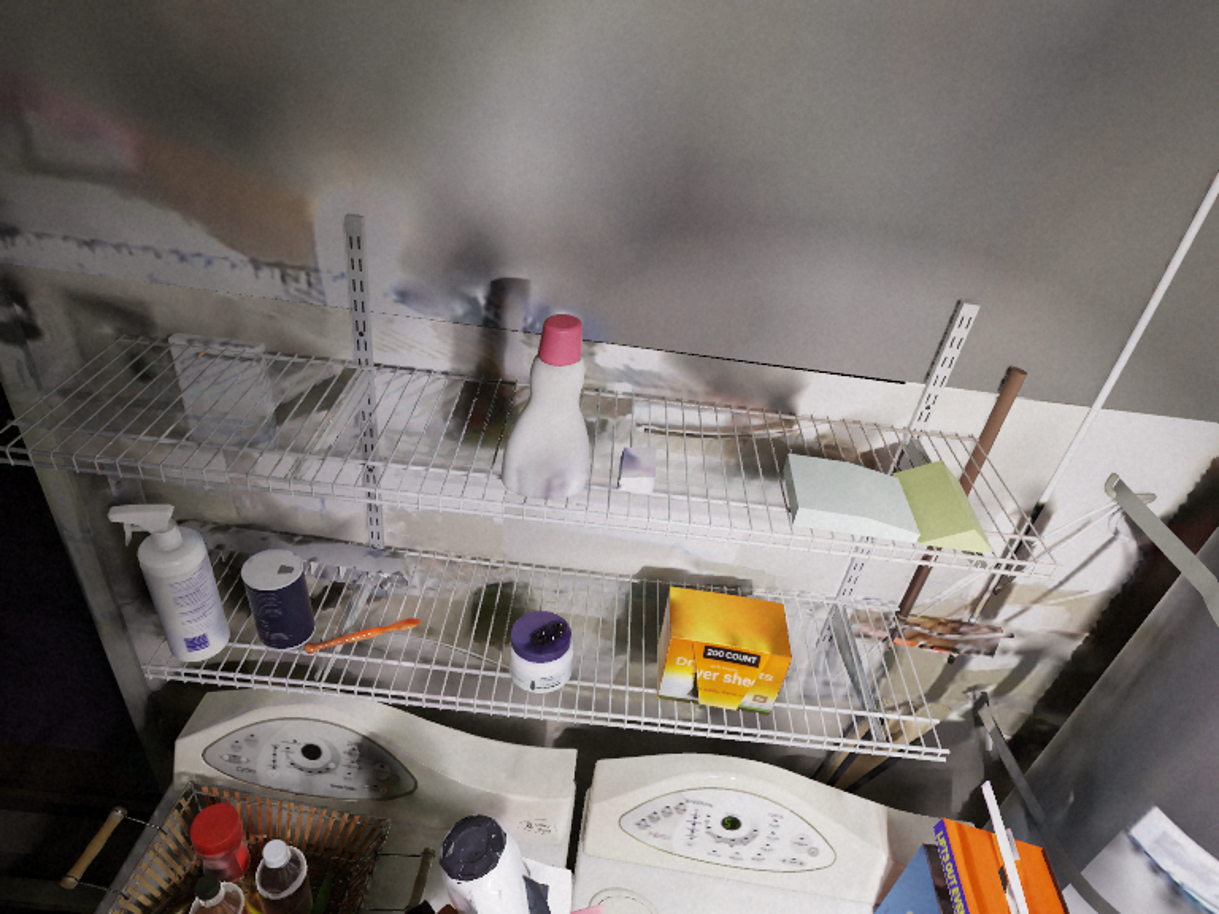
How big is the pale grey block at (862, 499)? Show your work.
Real size ≈ 15.8 cm
Opposite edges: (785, 488), (909, 507)
Apparent size = √((909 - 785)² + (507 - 488)²) = 125 px
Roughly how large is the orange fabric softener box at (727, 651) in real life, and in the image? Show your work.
Real size ≈ 20.7 cm
Opposite edges: (658, 641), (790, 661)
Apparent size = √((790 - 658)² + (661 - 641)²) = 134 px
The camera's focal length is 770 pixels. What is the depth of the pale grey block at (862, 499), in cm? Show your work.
Distance = focal length · real size / apparent size = 770 · 15.8 / 125 = 97.3 cm
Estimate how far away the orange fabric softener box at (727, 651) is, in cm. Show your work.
Distance = focal length · real size / apparent size = 770 · 20.7 / 134 = 118.9 cm
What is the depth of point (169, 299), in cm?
114.2
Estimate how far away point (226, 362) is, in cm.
117.3
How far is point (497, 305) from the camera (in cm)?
112.7
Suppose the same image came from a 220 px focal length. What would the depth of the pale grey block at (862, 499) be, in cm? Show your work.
Distance = focal length · real size / apparent size = 220 · 15.8 / 125 = 27.8 cm
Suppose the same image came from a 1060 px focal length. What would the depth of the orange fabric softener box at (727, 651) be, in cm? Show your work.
Distance = focal length · real size / apparent size = 1060 · 20.7 / 134 = 163.7 cm
